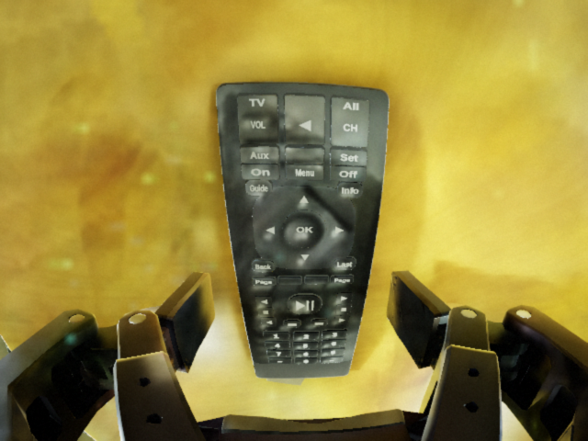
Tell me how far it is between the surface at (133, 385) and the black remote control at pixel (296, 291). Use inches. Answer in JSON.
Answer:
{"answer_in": 3.3}
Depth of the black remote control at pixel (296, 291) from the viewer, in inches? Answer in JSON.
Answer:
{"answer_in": 4.3}
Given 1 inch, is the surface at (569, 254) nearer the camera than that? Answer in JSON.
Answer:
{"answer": false}
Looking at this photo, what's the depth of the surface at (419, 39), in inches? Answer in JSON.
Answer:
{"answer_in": 2.5}
